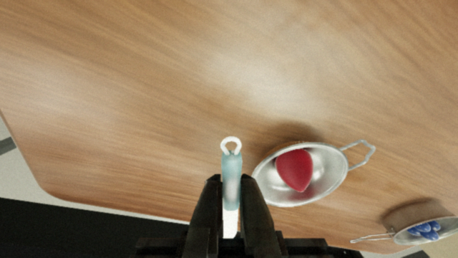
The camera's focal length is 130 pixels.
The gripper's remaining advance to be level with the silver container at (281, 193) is 0.04 m.
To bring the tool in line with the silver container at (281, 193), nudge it right.
